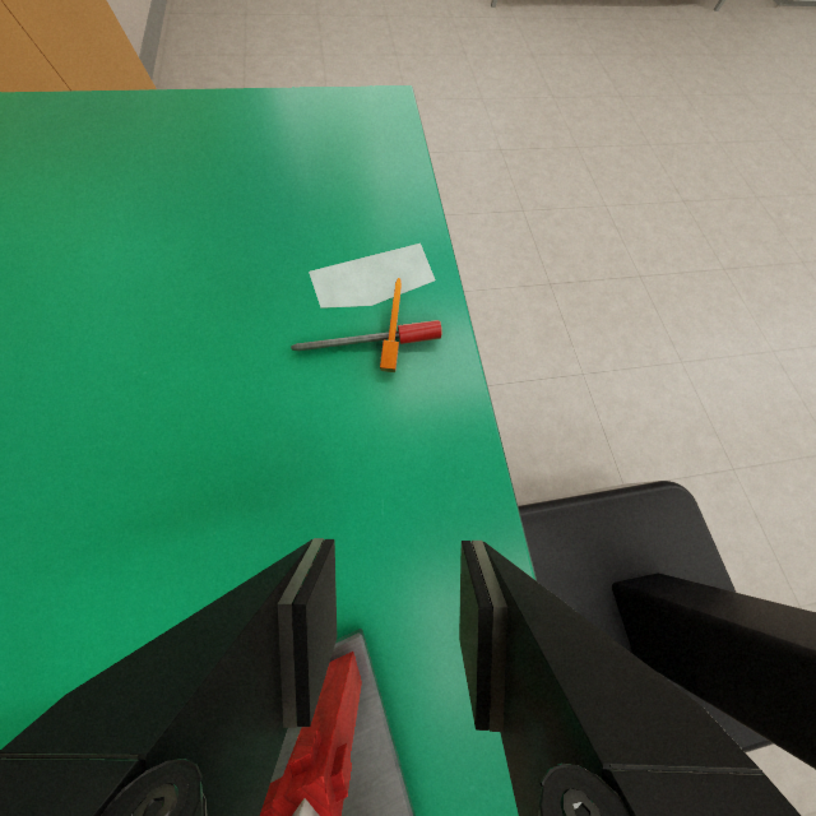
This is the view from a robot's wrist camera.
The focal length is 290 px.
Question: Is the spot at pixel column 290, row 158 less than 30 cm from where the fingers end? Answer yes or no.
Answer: no

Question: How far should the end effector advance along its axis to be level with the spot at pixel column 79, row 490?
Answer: approx. 11.8 cm

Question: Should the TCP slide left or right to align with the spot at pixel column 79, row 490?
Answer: left

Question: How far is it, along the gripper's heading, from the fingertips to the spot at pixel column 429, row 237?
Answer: approx. 22.5 cm

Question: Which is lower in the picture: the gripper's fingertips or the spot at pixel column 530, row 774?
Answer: the spot at pixel column 530, row 774

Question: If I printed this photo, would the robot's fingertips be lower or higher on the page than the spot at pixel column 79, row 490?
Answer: lower

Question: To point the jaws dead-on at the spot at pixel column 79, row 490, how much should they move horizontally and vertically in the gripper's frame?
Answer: left: 21.7 cm / down: 2.0 cm

